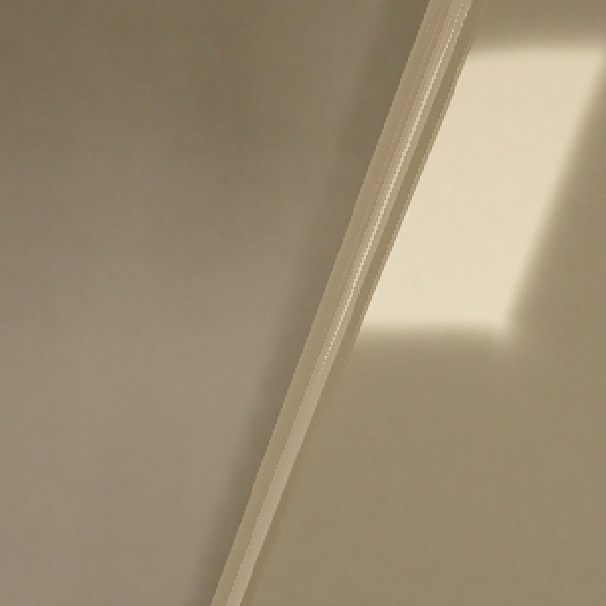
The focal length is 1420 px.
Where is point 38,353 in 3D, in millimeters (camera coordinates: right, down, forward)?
(-32, 6, 171)

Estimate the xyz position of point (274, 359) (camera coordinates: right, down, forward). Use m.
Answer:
(-0.004, 0.007, 0.175)

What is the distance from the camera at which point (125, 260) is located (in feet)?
0.534

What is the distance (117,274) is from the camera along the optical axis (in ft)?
0.538

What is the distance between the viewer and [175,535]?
0.196m

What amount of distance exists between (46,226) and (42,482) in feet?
0.141

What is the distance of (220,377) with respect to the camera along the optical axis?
17.6cm

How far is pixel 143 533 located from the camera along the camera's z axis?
0.195 metres

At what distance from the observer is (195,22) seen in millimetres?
143

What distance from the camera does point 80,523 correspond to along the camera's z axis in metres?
0.193

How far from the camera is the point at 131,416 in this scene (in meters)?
0.180

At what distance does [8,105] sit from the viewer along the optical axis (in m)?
0.148

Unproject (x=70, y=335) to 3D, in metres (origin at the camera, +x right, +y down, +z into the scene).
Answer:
(-0.028, 0.004, 0.170)
